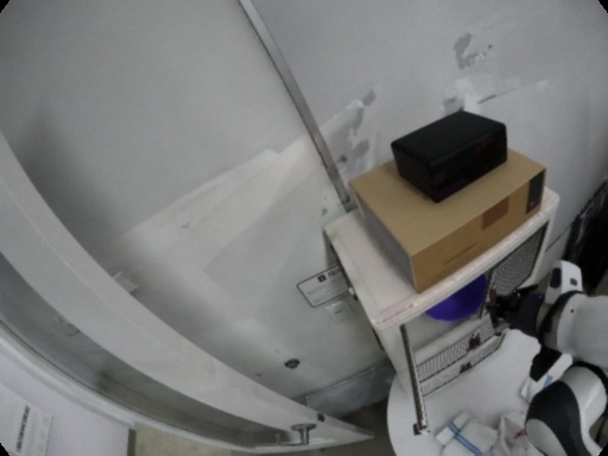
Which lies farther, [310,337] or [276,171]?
[310,337]

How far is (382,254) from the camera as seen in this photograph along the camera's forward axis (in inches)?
18.31

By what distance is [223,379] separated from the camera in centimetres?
43.4

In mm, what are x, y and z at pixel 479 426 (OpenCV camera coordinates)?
(650, 738, 586)

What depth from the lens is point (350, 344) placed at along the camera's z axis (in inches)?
38.97

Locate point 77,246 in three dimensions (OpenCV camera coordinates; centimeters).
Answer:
(-31.5, 2.6, 25.9)

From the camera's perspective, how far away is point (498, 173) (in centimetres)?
33.6

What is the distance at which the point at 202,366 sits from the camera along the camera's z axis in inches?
15.77

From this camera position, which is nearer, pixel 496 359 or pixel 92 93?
pixel 92 93

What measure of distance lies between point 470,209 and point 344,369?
108.3 cm

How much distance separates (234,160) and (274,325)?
56.0 cm

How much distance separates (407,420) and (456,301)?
628mm

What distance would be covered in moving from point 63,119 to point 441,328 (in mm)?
1024

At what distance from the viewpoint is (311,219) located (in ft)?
2.046

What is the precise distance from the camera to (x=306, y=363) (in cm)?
100.3

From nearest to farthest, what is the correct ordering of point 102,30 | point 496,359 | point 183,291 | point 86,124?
1. point 102,30
2. point 86,124
3. point 183,291
4. point 496,359

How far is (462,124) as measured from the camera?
0.352 m
